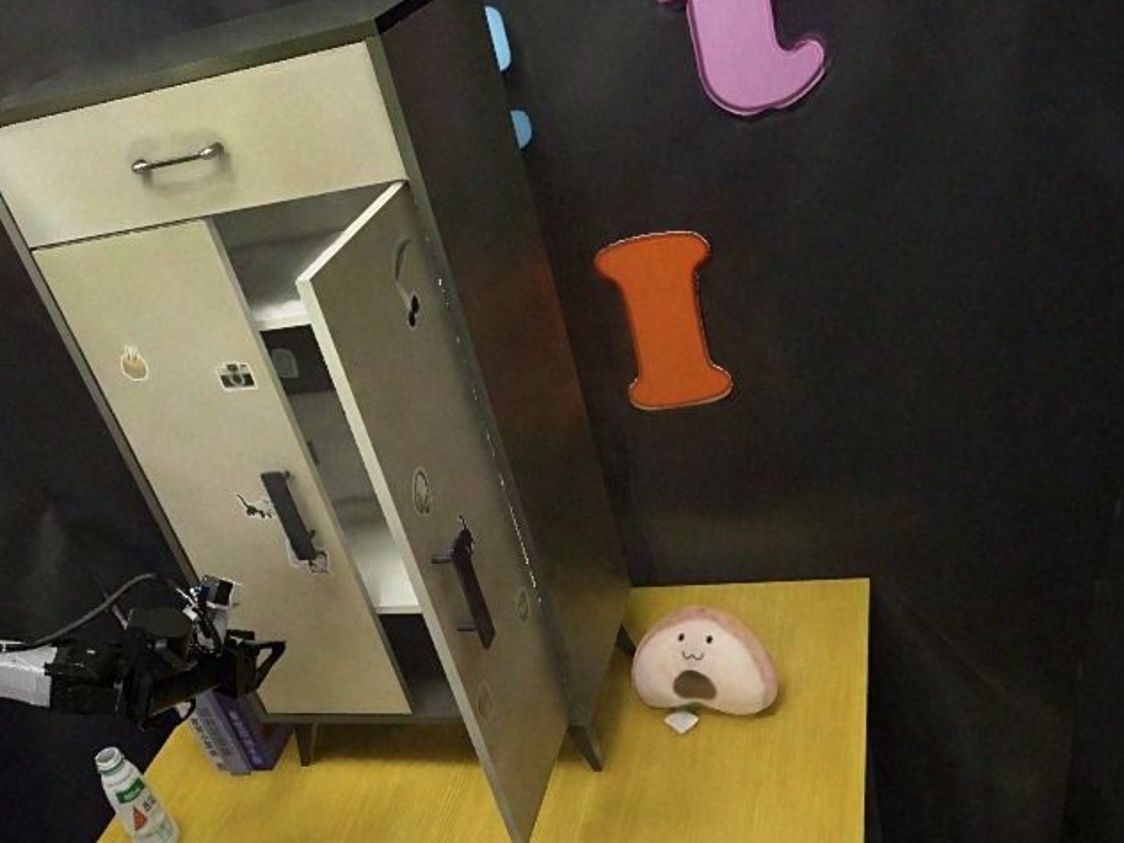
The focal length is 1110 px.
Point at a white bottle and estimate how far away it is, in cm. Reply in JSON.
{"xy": [127, 794], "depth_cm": 168.1}
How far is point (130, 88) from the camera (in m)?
1.188
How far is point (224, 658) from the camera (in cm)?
135.7
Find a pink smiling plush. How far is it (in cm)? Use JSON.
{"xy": [701, 662], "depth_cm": 164.8}
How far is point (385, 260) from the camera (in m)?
1.126
